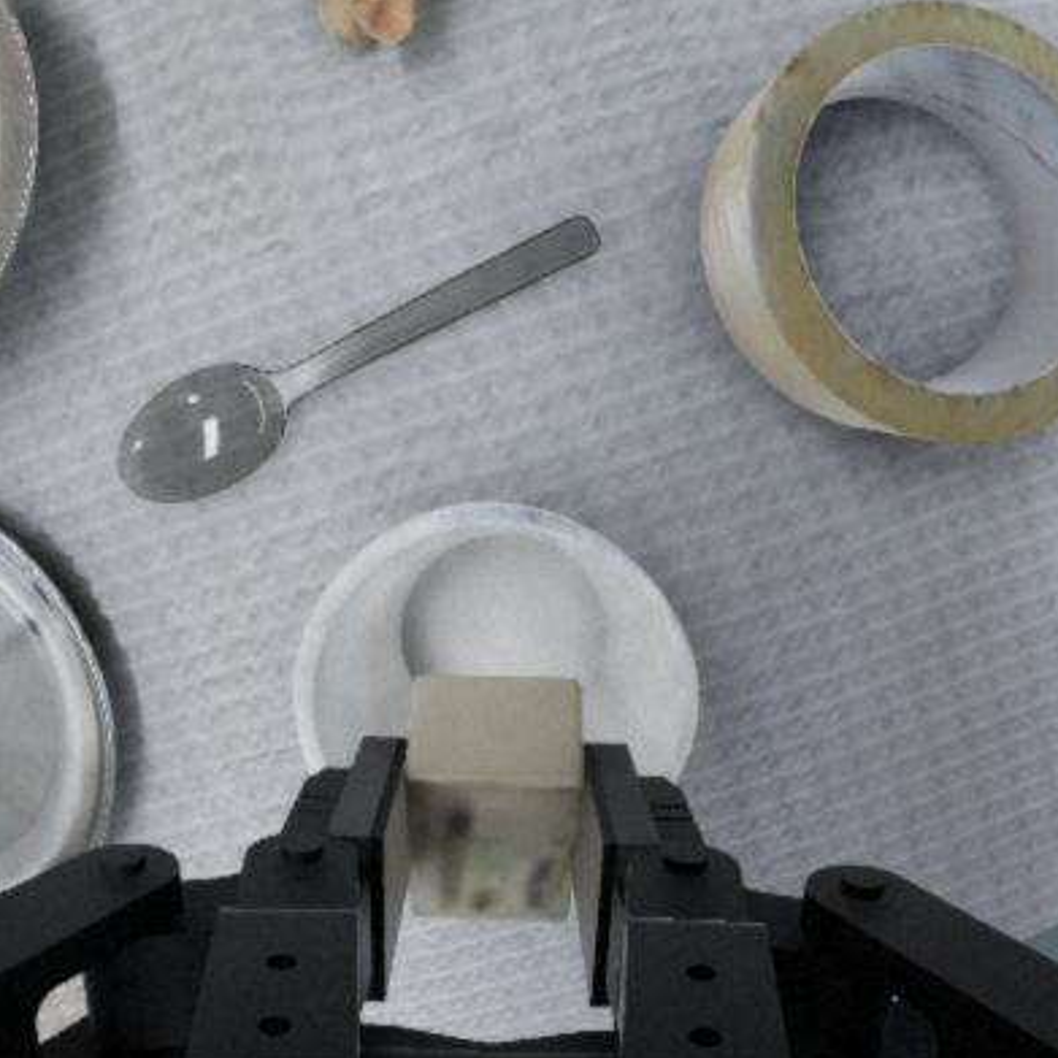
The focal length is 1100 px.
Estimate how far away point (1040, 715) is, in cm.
28.5
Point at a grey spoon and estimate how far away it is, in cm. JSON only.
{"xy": [207, 418], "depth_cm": 27.3}
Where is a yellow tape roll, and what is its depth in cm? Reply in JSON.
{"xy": [1043, 131], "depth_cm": 21.9}
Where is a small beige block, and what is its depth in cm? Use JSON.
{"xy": [469, 840], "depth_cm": 15.2}
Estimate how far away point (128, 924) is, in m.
0.100
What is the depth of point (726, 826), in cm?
29.4
